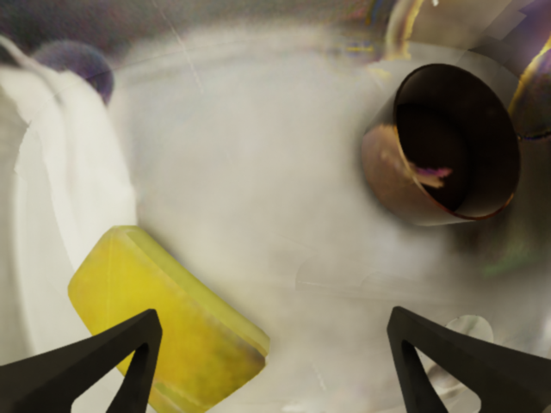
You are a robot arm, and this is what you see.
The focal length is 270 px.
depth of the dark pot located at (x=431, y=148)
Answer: 139mm.
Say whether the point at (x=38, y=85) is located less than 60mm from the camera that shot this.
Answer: No.
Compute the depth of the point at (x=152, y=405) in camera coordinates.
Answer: 112mm.
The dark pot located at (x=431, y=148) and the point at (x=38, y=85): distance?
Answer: 268mm.
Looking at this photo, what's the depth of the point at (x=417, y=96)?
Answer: 131mm.
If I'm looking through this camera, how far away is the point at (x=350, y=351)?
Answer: 137mm.
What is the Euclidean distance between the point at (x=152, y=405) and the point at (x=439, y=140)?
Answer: 227mm.
